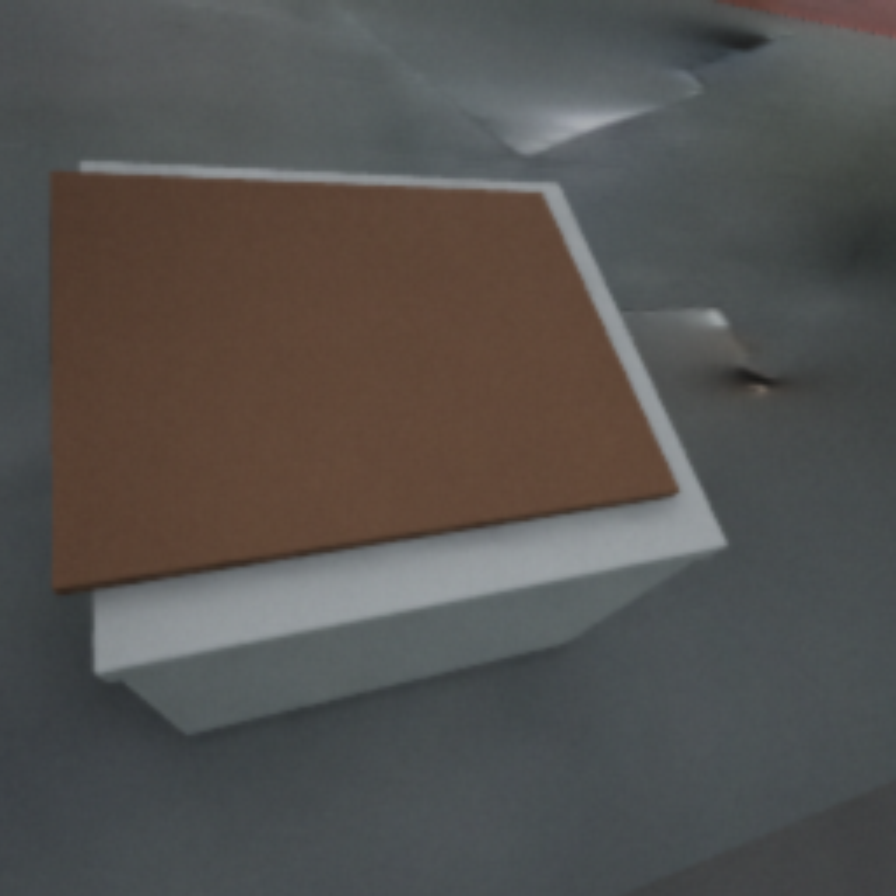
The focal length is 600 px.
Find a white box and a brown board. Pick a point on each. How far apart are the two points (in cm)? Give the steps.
White box: pixel (491, 575), depth ≈ 58.5 cm
Brown board: pixel (239, 379), depth ≈ 59.0 cm
Offset in the image plane ≈ 31.2 cm
Depth offset = 59.0 - 58.5 = 0.5 cm
Total distance = sqrt(offset in the image plane^2 + depth offset^2) = sqrt(31.2^2 + 0.5^2) = 31.2 cm
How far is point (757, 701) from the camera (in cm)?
110.7
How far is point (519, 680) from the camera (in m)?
1.009
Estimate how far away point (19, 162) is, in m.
1.234
